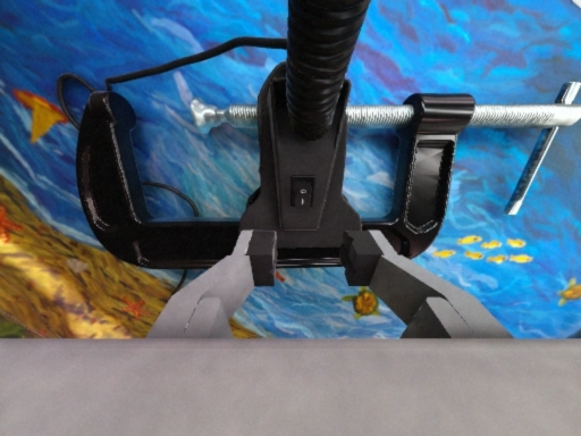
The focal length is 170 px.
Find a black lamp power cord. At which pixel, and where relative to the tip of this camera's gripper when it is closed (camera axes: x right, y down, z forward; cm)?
[249,40], offset (-2.9, -10.0, 0.6)

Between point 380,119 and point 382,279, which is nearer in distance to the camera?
point 382,279

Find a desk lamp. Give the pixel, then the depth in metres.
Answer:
[288,192], 0.106 metres

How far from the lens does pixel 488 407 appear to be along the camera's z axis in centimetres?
2.4

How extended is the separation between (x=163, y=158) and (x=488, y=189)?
0.307 m

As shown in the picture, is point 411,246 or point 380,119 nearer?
point 380,119

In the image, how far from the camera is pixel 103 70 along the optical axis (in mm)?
138

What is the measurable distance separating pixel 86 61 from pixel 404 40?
0.812 ft

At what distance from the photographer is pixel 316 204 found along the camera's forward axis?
0.111m

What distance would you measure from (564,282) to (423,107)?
0.281 m

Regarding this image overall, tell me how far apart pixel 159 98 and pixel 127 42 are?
40mm

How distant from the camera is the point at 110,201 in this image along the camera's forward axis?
0.141 m

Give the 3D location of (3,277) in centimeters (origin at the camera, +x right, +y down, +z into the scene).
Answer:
(-30.2, 6.3, 18.4)

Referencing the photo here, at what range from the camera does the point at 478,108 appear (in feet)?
0.413

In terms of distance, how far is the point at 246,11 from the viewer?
0.421ft

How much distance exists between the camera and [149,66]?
0.452ft

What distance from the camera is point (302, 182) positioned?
10.2cm

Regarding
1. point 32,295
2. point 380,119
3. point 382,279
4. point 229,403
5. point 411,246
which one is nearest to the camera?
point 229,403

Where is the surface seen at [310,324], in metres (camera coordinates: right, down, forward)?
(0.025, 0.131, 0.216)
